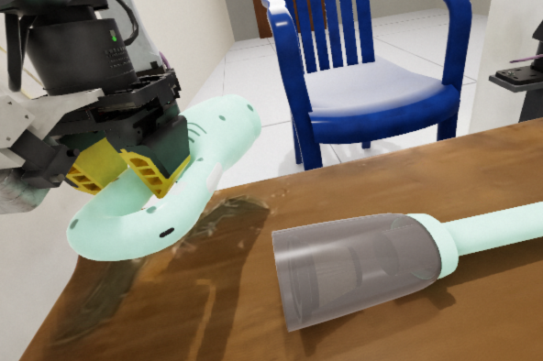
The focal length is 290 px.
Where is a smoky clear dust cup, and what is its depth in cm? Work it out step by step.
Pixel: (371, 263)
Opposite edges: (278, 282), (455, 246)
Size in pixels = sqrt((455 - 278)^2 + (282 - 246)^2) = 181 px
Real size ≈ 15.1 cm
Distance = focal length * real size / size in pixels = 290 * 15.1 / 181 = 24.2 cm
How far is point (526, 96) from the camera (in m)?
0.668
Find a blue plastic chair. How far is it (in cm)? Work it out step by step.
Pixel: (334, 117)
Opposite edges: (274, 43), (470, 2)
Size in pixels = sqrt((470 - 274)^2 + (43 - 2)^2) = 200 px
Real size ≈ 41.5 cm
Distance = focal length * real size / size in pixels = 290 * 41.5 / 200 = 60.2 cm
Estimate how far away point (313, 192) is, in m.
0.415
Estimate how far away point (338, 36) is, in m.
0.961
